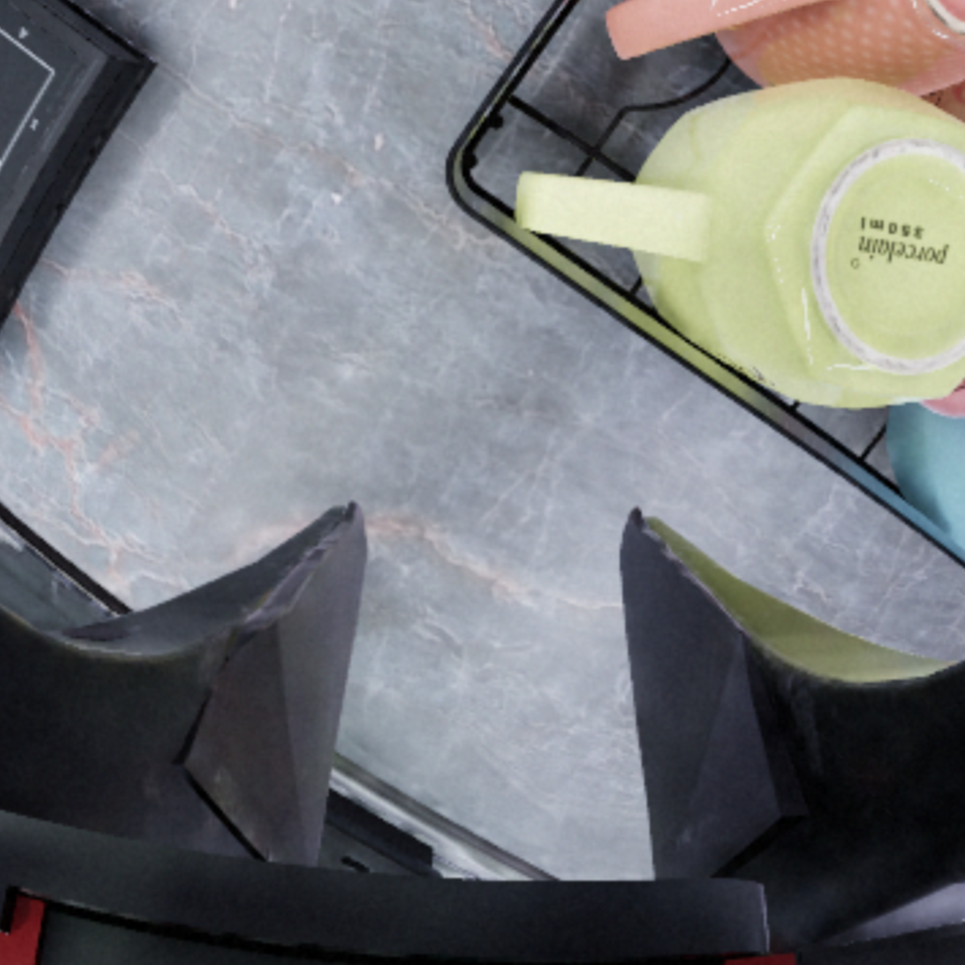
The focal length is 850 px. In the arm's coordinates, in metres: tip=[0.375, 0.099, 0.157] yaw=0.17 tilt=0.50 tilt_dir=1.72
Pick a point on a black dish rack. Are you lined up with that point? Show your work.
Black dish rack: at (564, 254)
Where the gripper would land: (495, 306)
Gap right in the picture ≈ 0.021 m
Gap up in the picture ≈ 0.024 m
Picture right, in the arm's axes = (cos(yaw), sin(yaw)) = (cos(0.17), sin(0.17)) = (0.986, 0.169)
Picture up, in the arm's axes = (-sin(yaw), cos(yaw)) = (-0.169, 0.986)
Move = gap right · picture right + gap up · picture up = 0.021 · (0.986, 0.169) + 0.024 · (-0.169, 0.986) = (0.017, 0.027) m
Goal = tip + move = (0.375, 0.099) + (0.017, 0.027) = (0.392, 0.126) m
Distance to move = √(0.017² + 0.027²) = 0.032 m
Lined up (within 0.02 m)? 0.032 ≥ 0.02, so no
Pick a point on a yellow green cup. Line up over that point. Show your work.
Yellow green cup: at (901, 267)
Where the gripper would land: (495, 306)
Gap right in the picture ≈ 0.080 m
Gap up in the picture ≈ 0.040 m
Picture right, in the arm's axes = (cos(yaw), sin(yaw)) = (cos(0.17), sin(0.17)) = (0.986, 0.169)
Picture up, in the arm's axes = (-sin(yaw), cos(yaw)) = (-0.169, 0.986)
Move = gap right · picture right + gap up · picture up = 0.080 · (0.986, 0.169) + 0.040 · (-0.169, 0.986) = (0.072, 0.053) m
Goal = tip + move = (0.375, 0.099) + (0.072, 0.053) = (0.447, 0.152) m
Distance to move = √(0.072² + 0.053²) = 0.089 m
Lined up before the move (within 0.02 m)? 0.089 ≥ 0.02, so no
